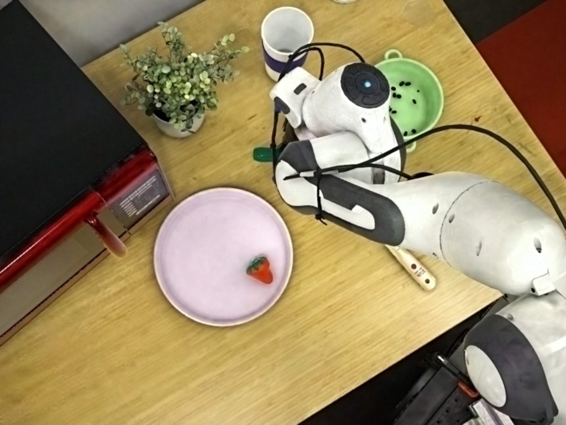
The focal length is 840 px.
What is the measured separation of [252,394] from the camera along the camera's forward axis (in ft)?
4.800

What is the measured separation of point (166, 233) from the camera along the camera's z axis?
1513mm

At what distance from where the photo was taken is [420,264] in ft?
4.951

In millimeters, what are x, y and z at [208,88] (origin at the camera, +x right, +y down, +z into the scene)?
(-122, -201, 1373)

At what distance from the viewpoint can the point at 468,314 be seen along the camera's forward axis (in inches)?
59.20

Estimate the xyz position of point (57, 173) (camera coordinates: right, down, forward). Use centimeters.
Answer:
(-33.1, -5.7, 124.0)

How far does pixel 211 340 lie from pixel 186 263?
0.470 feet

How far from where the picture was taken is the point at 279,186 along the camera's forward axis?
3.746 ft

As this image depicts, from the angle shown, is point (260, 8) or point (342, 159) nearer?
point (342, 159)

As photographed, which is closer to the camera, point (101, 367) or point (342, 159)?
point (342, 159)

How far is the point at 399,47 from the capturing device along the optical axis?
5.273 feet

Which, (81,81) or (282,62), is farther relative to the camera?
(282,62)

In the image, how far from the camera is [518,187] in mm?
1556

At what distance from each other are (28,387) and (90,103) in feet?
1.715

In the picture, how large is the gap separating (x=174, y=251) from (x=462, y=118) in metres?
0.587

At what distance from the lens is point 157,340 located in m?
1.478

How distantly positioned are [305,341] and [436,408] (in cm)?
26.2
